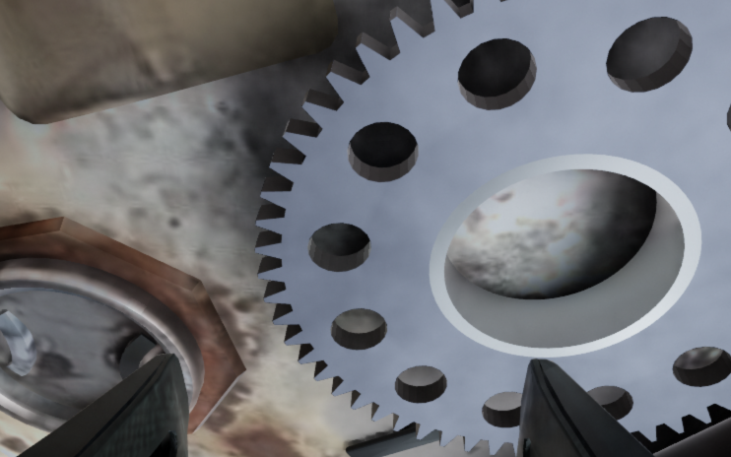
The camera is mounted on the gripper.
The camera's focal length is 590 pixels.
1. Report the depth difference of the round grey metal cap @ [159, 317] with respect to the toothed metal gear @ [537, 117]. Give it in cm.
4.9 centimeters
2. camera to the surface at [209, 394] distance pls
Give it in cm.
17.0 centimeters
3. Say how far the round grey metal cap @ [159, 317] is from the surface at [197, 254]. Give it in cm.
1.9 centimeters
